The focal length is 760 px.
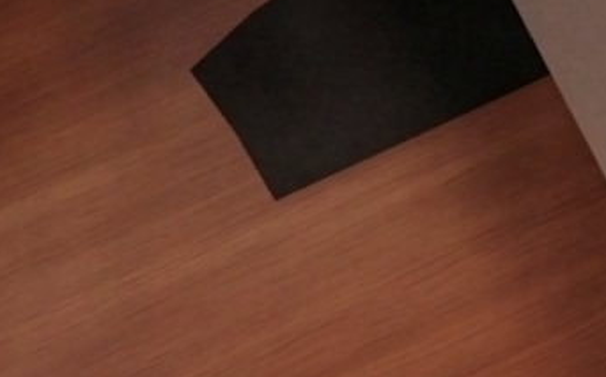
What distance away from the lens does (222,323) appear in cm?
17.0

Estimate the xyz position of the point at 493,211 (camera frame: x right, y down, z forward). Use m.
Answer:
(0.044, 0.006, 0.182)

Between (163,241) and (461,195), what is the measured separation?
0.229 feet

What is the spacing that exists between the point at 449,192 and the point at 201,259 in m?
0.060

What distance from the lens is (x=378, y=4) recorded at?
0.186 meters

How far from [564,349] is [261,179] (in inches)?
3.12

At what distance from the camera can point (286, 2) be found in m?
0.184

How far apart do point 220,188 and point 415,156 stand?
0.046 m

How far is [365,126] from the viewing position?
0.181 meters

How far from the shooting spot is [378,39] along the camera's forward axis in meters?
0.185

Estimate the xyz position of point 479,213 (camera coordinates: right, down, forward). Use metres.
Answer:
(0.040, 0.006, 0.182)

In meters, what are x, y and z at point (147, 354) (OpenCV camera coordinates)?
(-0.035, 0.037, 0.167)

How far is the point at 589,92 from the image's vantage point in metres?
0.178

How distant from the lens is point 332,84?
18.2 cm

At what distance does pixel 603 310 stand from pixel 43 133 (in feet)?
0.444

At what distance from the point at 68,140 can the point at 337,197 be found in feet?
0.209

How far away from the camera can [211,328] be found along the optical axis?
0.557 ft

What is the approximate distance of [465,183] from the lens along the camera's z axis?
0.599ft
